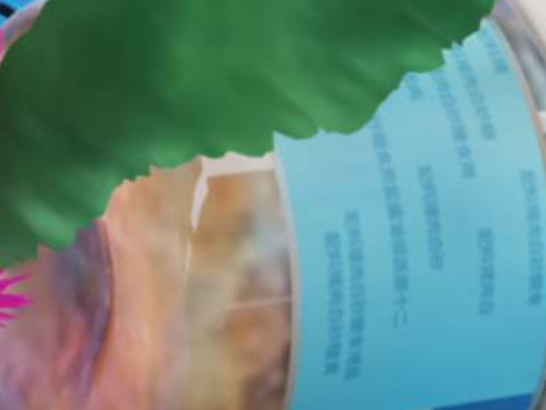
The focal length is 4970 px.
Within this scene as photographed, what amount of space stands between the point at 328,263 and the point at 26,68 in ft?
0.277

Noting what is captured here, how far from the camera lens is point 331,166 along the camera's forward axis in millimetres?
592

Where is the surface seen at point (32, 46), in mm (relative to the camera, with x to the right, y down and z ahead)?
(-25, -16, 514)

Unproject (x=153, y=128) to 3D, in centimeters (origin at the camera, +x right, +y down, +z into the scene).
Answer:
(-1.2, -0.8, 50.5)

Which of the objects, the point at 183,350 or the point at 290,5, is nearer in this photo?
the point at 290,5

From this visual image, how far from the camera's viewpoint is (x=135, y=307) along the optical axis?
0.589m

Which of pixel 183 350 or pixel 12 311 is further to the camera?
pixel 12 311

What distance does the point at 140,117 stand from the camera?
505mm

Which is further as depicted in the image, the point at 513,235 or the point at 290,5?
the point at 513,235

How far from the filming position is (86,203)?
52.2 cm

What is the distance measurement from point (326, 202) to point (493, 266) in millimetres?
24

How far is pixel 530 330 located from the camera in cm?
60.7

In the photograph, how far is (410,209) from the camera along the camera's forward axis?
23.45 inches

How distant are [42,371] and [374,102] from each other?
0.142 metres

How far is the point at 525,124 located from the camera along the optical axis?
606mm

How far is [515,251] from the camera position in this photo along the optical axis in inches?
23.73

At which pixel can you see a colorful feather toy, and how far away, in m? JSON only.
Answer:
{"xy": [253, 41], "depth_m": 0.489}
